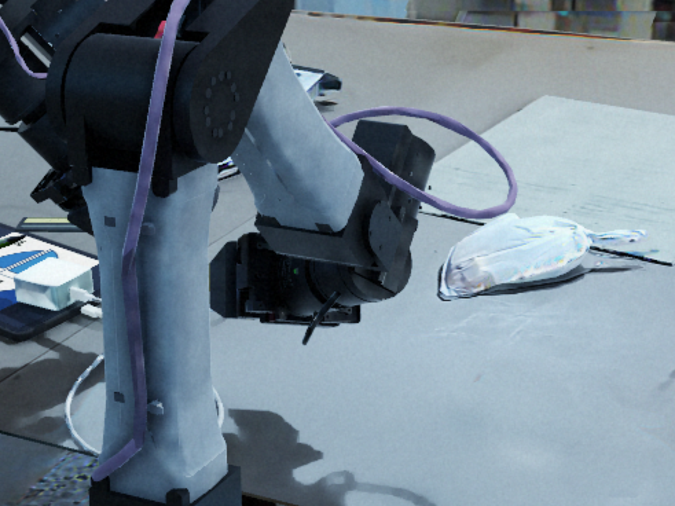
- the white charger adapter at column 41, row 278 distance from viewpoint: 4.7 ft
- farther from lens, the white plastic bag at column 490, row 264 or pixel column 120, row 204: The white plastic bag at column 490, row 264
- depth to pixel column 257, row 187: 3.2 ft
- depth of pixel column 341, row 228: 3.3 ft
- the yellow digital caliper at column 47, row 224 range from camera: 4.7 ft
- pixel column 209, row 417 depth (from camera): 2.9 ft
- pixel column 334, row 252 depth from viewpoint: 3.4 ft
